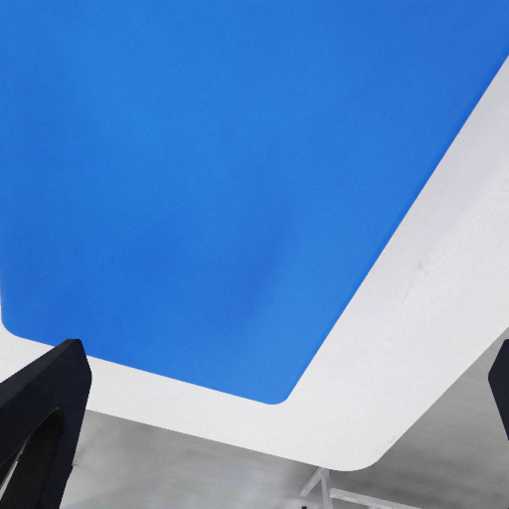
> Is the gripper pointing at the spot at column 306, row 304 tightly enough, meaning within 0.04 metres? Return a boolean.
False
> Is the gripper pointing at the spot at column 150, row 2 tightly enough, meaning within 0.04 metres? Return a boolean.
False
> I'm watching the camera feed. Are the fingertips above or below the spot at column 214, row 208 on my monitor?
Below
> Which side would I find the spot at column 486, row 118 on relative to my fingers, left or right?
right
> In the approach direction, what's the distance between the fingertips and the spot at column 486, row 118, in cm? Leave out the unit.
17.5
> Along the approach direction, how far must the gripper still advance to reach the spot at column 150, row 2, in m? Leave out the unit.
0.103
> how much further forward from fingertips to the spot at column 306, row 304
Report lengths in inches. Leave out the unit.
4.0
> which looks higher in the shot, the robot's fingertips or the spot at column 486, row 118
The spot at column 486, row 118
